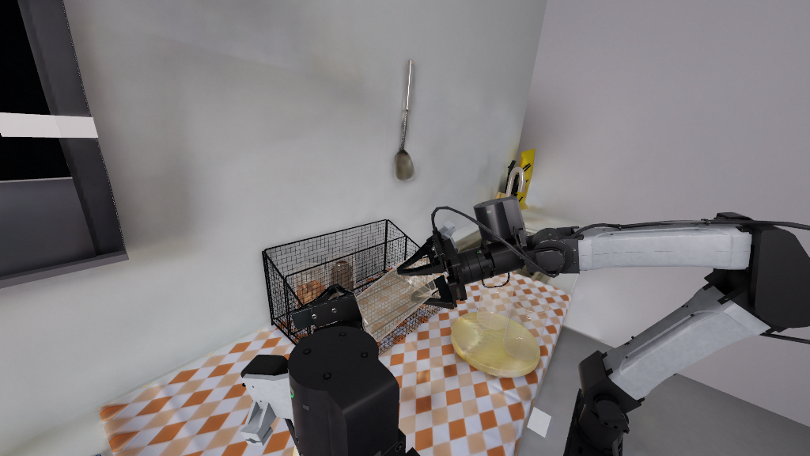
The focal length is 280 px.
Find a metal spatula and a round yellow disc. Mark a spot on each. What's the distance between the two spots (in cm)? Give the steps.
Metal spatula: pixel (405, 159), depth ~ 101.3 cm
Round yellow disc: pixel (479, 355), depth ~ 66.1 cm
Offset across the image ~ 57.3 cm
Depth offset = 101.3 - 66.1 = 35.2 cm
Straight-line distance = sqrt(offset across the image**2 + depth offset**2) = sqrt(57.3**2 + 35.2**2) = 67.2 cm
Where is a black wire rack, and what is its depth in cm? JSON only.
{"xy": [265, 265], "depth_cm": 67.7}
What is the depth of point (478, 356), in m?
0.658
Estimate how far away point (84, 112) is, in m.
0.352
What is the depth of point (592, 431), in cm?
48.8
